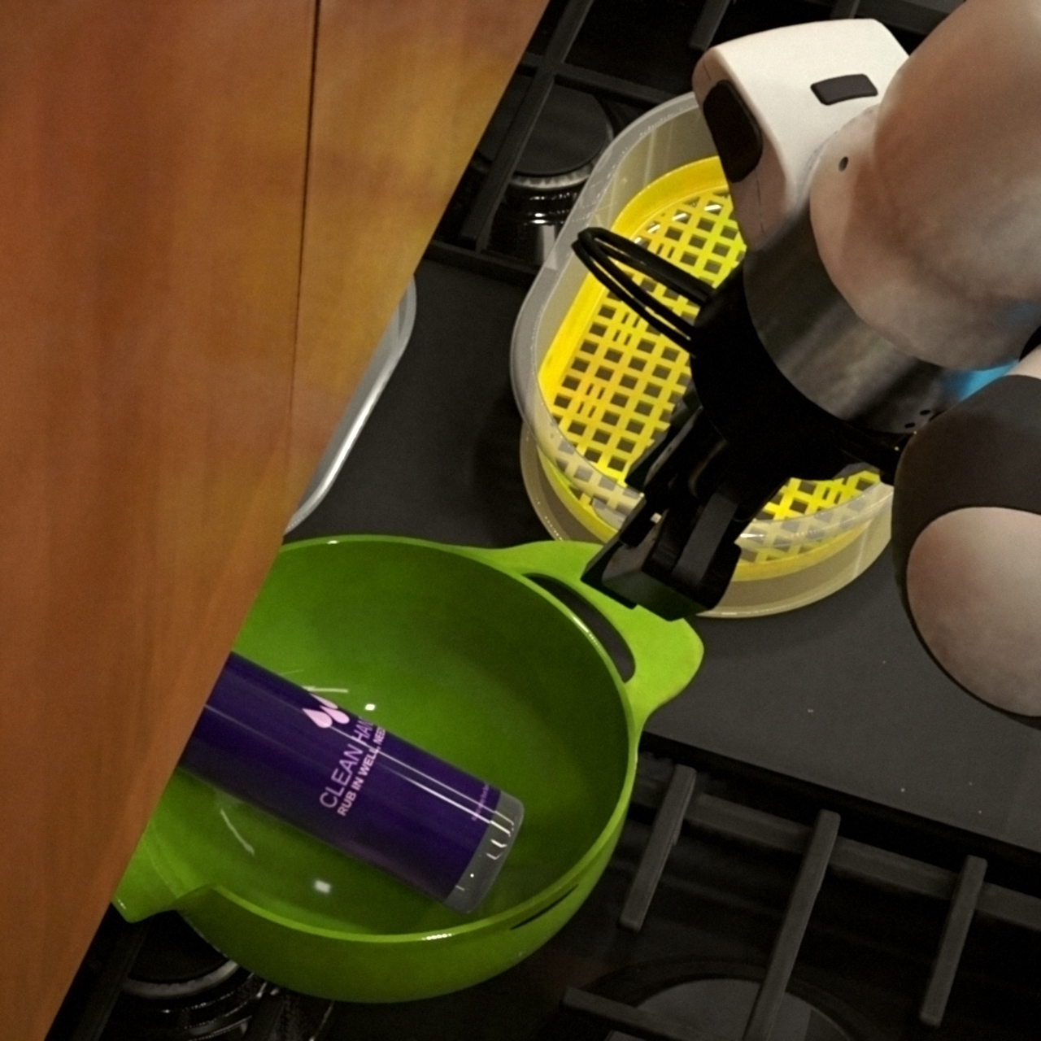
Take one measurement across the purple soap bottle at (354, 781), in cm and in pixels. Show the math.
Physical size: about 4.7 cm
Opposite edges: (323, 842), (382, 728)
Size in the image = sqrt((382 - 323)^2 + (842 - 728)^2) = 128 px
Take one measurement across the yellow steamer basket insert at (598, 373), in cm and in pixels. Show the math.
Physical size: about 5.4 cm
Opposite edges: (553, 341), (659, 416)
Size in the image = sqrt((659 - 553)^2 + (416 - 341)^2) = 130 px
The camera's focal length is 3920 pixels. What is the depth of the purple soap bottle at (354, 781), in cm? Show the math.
Distance = focal length * physical size / size in the image = 3920 * 4.7 / 128 = 143.9 cm
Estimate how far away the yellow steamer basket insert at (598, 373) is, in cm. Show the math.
Distance = focal length * physical size / size in the image = 3920 * 5.4 / 130 = 162.8 cm
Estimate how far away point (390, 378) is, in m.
1.660
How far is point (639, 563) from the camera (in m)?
1.228
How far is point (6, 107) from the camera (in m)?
0.701
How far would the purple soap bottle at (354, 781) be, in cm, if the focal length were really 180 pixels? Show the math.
Distance = focal length * physical size / size in the image = 180 * 4.7 / 128 = 6.6 cm
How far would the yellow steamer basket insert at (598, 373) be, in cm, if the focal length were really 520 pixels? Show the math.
Distance = focal length * physical size / size in the image = 520 * 5.4 / 130 = 21.6 cm
